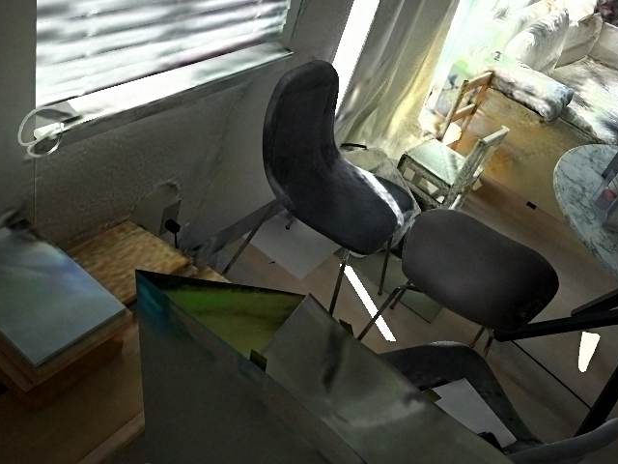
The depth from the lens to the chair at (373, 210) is 207 cm.
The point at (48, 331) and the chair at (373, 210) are 114 cm apart.
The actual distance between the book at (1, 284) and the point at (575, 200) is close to 161 cm.
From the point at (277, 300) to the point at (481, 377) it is 84 cm.
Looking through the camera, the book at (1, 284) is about 127 cm away.
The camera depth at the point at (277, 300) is 105 cm.
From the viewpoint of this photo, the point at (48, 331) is 122 cm away.
